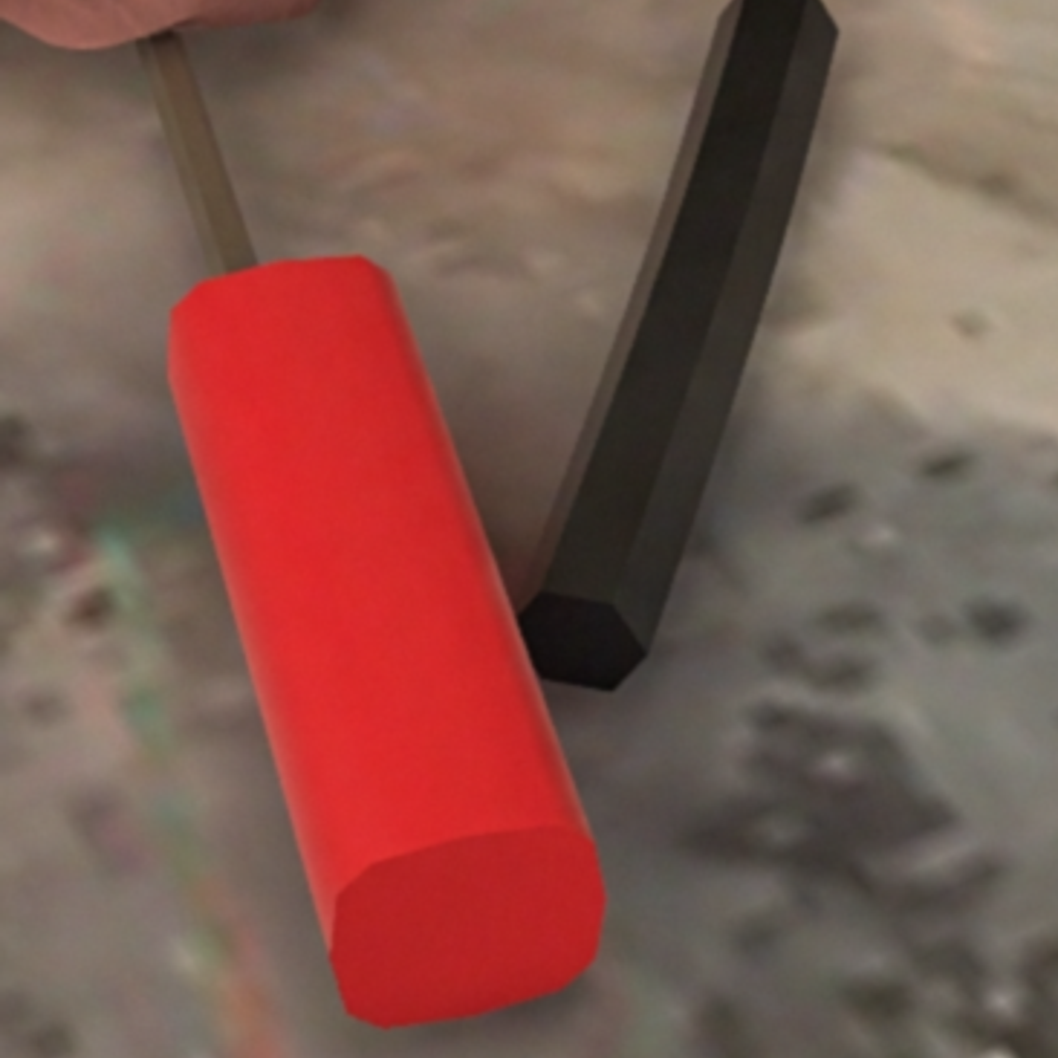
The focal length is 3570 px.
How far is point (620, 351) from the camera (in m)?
0.364
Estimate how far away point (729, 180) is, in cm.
38.0
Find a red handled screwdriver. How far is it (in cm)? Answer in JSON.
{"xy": [435, 842], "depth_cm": 29.5}
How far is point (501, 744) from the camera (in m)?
0.304
